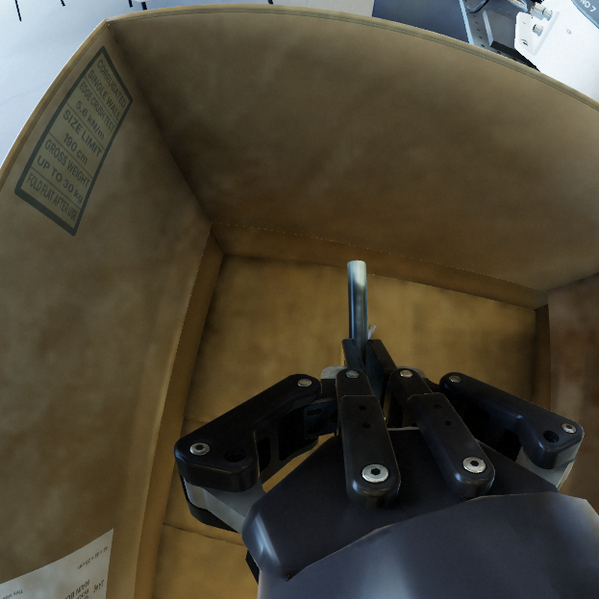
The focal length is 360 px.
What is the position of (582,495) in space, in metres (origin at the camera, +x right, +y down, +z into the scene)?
(0.202, 0.130, 0.167)

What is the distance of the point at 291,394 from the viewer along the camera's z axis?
114 millimetres

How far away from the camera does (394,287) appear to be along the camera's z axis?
0.337m

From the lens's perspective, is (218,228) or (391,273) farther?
(391,273)

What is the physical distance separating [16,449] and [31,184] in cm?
9.5

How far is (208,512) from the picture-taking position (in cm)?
8.4

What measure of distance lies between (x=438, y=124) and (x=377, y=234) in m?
0.107

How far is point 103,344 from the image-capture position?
0.498ft

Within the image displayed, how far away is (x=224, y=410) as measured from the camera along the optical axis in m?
0.303

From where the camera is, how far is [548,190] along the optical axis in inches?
6.17

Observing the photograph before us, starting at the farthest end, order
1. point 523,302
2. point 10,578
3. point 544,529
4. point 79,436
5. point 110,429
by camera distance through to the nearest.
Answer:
point 523,302
point 110,429
point 79,436
point 10,578
point 544,529

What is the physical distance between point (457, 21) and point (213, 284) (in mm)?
543

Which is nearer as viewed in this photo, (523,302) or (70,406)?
(70,406)

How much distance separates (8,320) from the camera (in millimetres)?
91

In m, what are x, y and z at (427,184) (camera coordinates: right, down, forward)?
(0.070, -0.064, 0.180)

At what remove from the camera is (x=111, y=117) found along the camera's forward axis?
128mm

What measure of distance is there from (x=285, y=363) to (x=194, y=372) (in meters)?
0.084

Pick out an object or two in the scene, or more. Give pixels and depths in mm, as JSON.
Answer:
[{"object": "pointed rod", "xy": [361, 311], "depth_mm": 176}]
